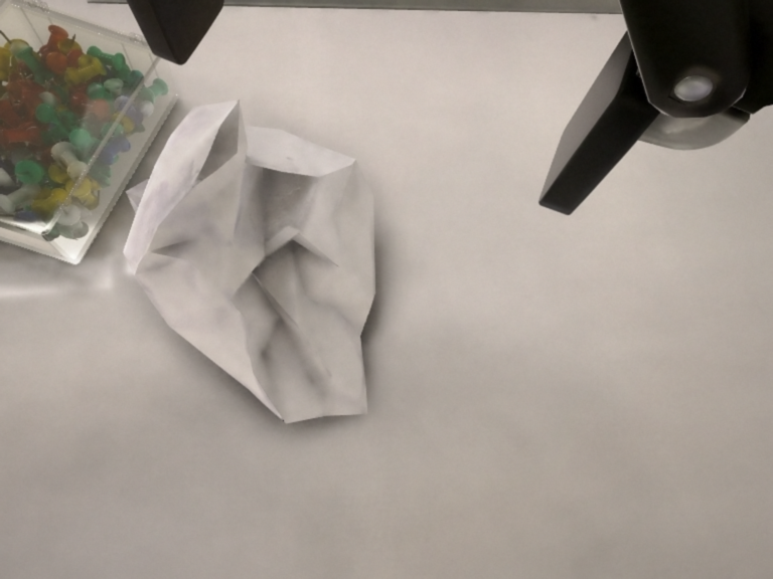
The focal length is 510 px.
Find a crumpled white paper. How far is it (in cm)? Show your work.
Pixel: (246, 218)
Edges: (243, 384), (256, 126)
Size in the image = √((256 − 243)² + (384 − 126)²) = 258 px
Real size ≈ 9.3 cm
Depth = focal length × real size / size in the image = 510 × 9.3 / 258 = 18.4 cm
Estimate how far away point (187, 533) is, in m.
0.170
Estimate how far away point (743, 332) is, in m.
0.230
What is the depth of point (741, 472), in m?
0.206
